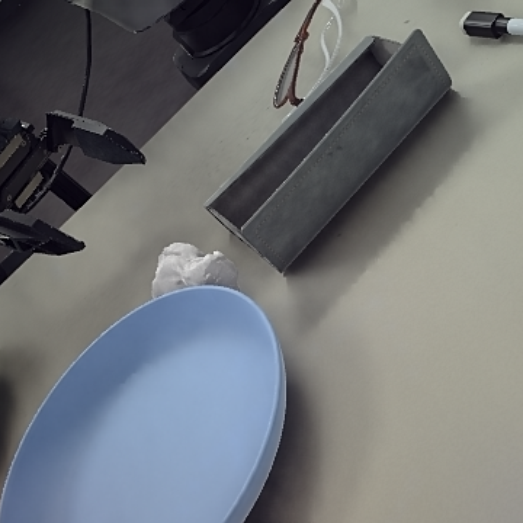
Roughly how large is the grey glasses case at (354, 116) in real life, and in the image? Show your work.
Physical span ≈ 15.6 cm
Edge pixels: (241, 240), (426, 38)
Span in pixels = sqrt((426 - 241)^2 + (240 - 38)^2) = 274 px
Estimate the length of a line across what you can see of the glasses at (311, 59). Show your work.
Physical span ≈ 3.0 cm
Edge pixels: (292, 50), (329, 69)
Span in pixels = sqrt((329 - 292)^2 + (69 - 50)^2) = 42 px
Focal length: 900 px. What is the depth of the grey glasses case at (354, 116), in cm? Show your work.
Depth = focal length * physical span / span in pixels = 900 * 15.6 / 274 = 51.2 cm
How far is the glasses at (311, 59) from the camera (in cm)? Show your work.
Depth = focal length * physical span / span in pixels = 900 * 3.0 / 42 = 64.3 cm
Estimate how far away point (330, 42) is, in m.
0.664
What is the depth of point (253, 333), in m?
0.498
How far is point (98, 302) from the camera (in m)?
0.633
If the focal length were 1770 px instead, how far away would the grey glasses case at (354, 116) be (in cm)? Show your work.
Depth = focal length * physical span / span in pixels = 1770 * 15.6 / 274 = 100.8 cm
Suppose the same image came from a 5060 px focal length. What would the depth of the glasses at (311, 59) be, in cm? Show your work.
Depth = focal length * physical span / span in pixels = 5060 * 3.0 / 42 = 361.4 cm
